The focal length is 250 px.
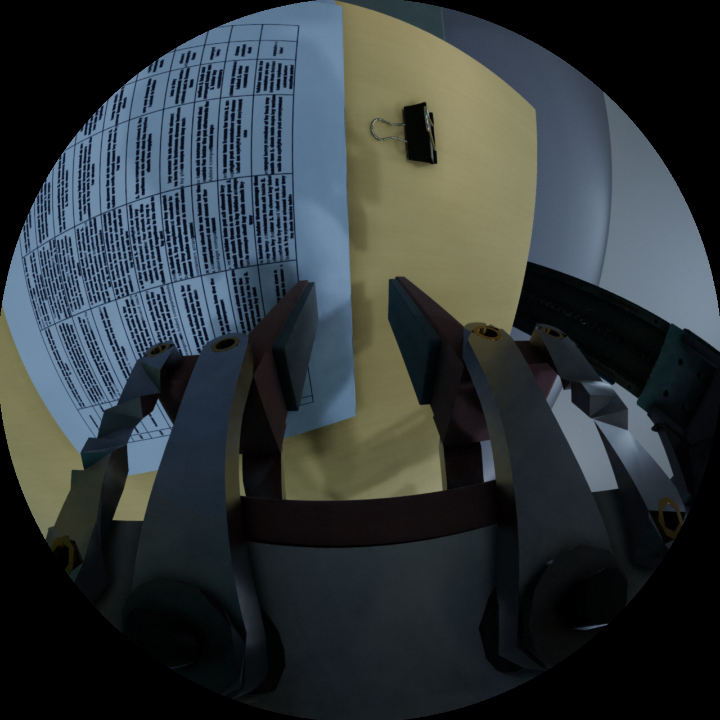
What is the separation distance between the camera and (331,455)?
223 millimetres

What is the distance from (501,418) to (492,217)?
22.1 cm

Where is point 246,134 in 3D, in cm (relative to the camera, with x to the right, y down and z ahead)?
(-4.9, -9.7, 6.9)

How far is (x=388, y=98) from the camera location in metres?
0.095

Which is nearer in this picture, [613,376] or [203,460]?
[203,460]

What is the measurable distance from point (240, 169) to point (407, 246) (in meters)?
0.115

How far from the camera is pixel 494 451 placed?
0.98 inches

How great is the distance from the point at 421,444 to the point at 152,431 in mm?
273

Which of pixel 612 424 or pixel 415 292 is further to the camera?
pixel 415 292

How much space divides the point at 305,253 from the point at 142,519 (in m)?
0.314

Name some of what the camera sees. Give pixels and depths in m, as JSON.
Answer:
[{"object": "black binder clip", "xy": [419, 141], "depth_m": 0.109}]

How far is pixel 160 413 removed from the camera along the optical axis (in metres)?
0.110

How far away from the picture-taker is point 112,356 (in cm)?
8.4

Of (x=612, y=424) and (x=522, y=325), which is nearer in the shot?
(x=612, y=424)

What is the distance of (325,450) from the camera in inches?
8.48

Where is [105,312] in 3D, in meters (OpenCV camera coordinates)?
(-0.122, -0.023, 0.074)

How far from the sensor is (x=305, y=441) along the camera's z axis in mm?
200

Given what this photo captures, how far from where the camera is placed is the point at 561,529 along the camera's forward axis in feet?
0.041
